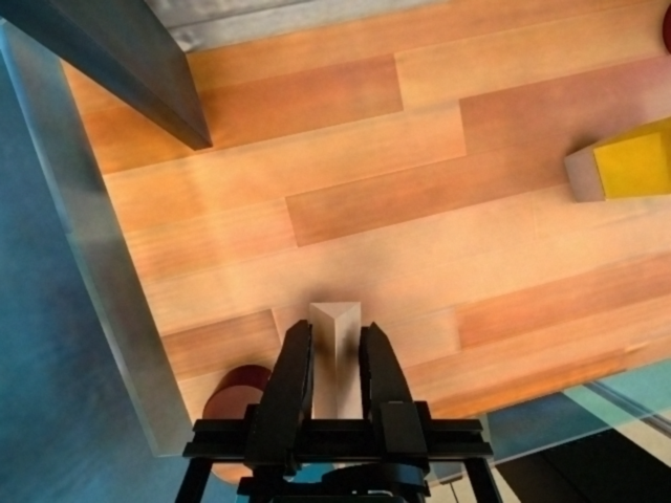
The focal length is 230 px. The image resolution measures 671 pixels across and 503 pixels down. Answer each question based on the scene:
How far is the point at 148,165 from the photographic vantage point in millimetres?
120

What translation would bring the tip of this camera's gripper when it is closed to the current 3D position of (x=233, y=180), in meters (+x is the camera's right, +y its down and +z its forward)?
(-0.055, -0.079, 0.009)

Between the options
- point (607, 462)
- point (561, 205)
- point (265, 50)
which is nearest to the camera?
point (265, 50)

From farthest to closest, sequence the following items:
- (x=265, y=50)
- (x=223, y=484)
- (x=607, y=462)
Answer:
(x=607, y=462), (x=223, y=484), (x=265, y=50)

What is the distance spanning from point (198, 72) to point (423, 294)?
0.171 m

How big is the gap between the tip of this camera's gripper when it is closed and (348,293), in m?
0.028

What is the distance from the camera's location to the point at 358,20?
12.1 cm

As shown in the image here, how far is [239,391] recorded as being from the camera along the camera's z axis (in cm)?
12.2

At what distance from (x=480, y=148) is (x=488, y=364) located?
0.446 feet

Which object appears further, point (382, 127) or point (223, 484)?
point (223, 484)

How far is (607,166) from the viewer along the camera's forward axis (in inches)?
4.76

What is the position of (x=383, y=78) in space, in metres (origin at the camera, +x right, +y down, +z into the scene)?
(0.026, -0.093, 0.125)

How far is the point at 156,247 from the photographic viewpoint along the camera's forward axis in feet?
0.413

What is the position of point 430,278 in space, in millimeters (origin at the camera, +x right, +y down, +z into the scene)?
(58, 16, 142)

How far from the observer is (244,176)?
125mm

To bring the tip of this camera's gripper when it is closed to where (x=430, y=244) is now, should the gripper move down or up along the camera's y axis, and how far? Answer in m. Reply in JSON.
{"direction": "up", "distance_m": 0.045}

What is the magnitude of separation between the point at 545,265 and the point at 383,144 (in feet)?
0.421

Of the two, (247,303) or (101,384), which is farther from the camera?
(101,384)

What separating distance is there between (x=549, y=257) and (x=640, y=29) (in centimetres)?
13.8

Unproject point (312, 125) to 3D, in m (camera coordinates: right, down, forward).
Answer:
(-0.012, -0.068, 0.125)

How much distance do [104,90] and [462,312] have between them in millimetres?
229

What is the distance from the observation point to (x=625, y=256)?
152 millimetres

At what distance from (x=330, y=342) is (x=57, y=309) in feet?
0.576

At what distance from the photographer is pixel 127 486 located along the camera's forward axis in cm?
16.4

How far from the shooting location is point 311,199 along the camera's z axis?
13.0 cm

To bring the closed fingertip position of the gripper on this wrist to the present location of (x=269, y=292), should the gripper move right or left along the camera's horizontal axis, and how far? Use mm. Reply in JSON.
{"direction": "left", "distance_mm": 38}
